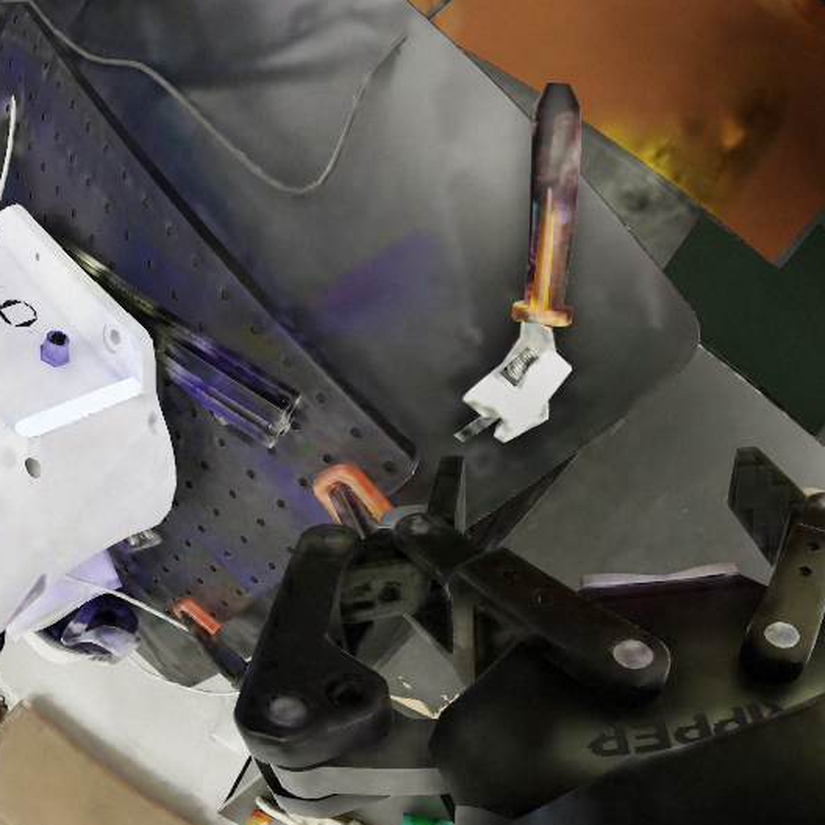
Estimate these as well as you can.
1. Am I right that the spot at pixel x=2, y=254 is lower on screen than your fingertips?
No
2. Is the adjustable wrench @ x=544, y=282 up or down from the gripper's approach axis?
Up
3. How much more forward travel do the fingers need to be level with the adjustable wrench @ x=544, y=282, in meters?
~0.073 m
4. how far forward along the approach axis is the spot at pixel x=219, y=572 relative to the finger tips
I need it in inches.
~4.3 in
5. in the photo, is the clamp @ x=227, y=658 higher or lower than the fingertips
Lower
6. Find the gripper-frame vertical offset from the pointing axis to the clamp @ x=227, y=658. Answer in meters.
0.234 m down
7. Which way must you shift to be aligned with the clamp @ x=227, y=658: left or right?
Left
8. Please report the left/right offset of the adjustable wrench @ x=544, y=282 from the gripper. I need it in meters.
0.013 m to the left
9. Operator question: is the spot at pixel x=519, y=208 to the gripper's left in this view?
Yes
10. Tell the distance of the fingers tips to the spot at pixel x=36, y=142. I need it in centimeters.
~39.5 cm
